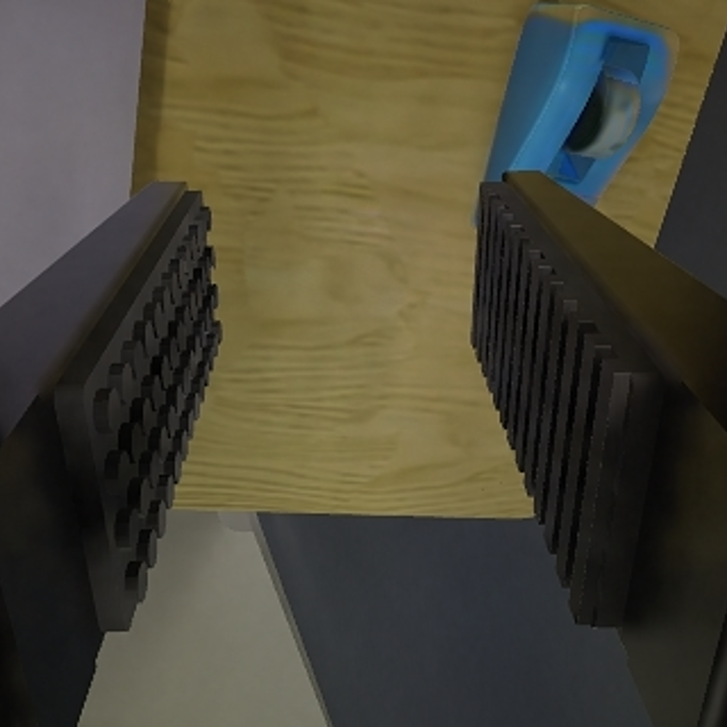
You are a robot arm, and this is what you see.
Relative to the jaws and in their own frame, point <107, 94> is 7 cm left, 0 cm up and 16 cm forward.
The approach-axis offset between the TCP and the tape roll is 25 cm.
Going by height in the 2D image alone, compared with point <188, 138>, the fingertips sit lower.
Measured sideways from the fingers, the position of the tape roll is 11 cm right.
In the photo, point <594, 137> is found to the right of the gripper.
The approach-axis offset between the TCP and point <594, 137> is 25 cm.
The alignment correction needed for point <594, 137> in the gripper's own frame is 11 cm right and 3 cm down.
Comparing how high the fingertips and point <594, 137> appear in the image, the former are lower.
